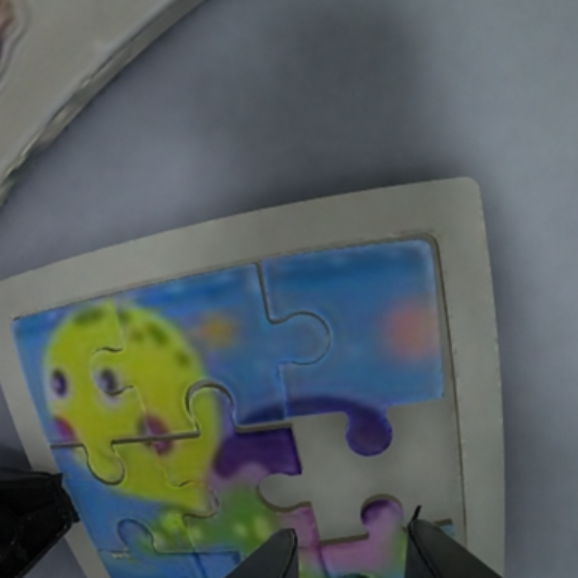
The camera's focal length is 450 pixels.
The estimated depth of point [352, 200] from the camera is 7.4 cm.
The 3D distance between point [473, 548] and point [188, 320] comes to 7.8 cm.
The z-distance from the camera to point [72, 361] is 8.5 cm.
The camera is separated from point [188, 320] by 8.1 cm.
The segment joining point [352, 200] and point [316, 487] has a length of 5.7 cm.
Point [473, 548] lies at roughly 8.1 cm from the camera.
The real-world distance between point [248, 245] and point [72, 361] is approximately 4.5 cm.
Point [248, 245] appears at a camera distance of 7.8 cm.
